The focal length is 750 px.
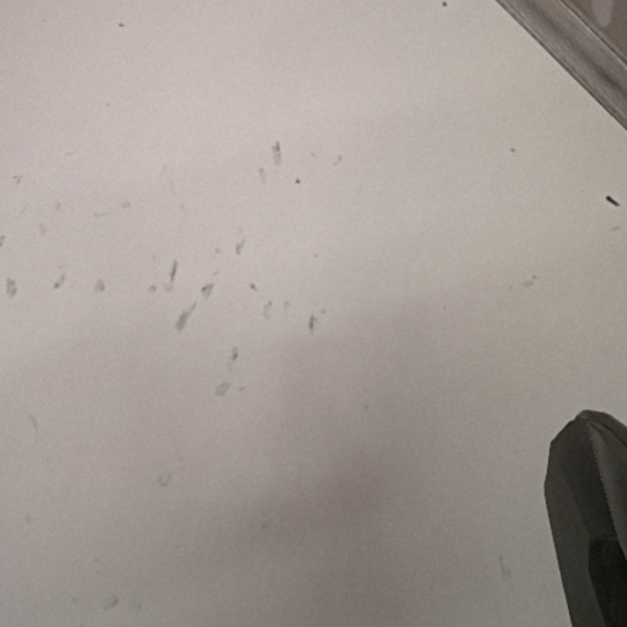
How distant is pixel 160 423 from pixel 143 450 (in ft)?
0.033

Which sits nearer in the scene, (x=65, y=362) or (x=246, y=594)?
(x=246, y=594)

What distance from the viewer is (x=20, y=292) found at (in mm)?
264

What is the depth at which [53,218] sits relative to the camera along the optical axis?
0.285 metres

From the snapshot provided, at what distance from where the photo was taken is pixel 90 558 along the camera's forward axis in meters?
0.212

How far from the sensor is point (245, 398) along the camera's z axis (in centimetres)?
24.0

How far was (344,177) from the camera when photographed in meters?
0.296

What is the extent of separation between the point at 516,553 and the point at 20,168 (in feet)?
0.769

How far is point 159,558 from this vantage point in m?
0.212

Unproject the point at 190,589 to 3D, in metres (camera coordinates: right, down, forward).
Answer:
(-0.034, 0.075, 0.208)

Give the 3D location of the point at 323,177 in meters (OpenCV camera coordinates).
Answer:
(0.004, -0.054, 0.296)

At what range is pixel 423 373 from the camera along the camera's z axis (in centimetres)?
24.5

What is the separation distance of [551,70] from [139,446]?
23.9 cm

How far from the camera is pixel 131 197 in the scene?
29.1cm

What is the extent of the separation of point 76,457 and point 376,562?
9.4 centimetres

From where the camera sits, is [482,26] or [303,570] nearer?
[303,570]

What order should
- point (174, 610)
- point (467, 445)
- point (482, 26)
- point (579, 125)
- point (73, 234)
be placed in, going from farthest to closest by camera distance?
point (482, 26) > point (579, 125) > point (73, 234) > point (467, 445) > point (174, 610)

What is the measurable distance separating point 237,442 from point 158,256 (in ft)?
0.266

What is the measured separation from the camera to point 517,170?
29.7 cm

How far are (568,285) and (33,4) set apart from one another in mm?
299

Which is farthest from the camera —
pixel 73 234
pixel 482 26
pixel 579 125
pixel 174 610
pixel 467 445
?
pixel 482 26

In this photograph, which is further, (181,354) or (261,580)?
(181,354)

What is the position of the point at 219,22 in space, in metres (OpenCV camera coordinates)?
(-0.046, -0.144, 0.358)
